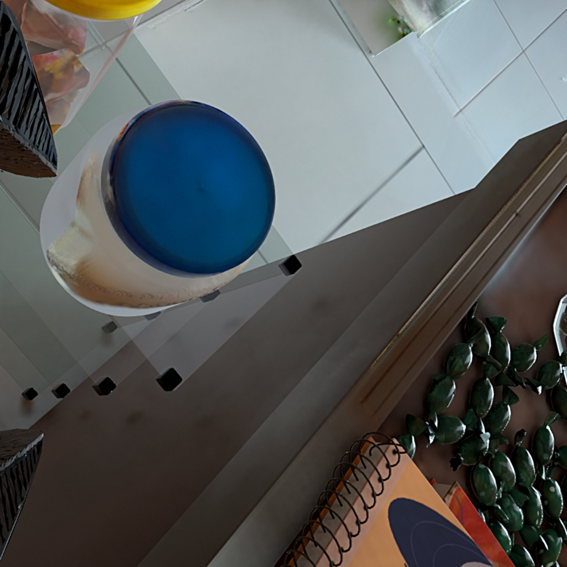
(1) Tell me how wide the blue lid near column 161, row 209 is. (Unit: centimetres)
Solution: 11.8cm
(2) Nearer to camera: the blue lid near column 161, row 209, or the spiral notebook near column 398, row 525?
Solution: the spiral notebook
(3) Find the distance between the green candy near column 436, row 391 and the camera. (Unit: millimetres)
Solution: 413mm
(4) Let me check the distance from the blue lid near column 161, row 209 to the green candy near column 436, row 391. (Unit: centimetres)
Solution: 20.8cm
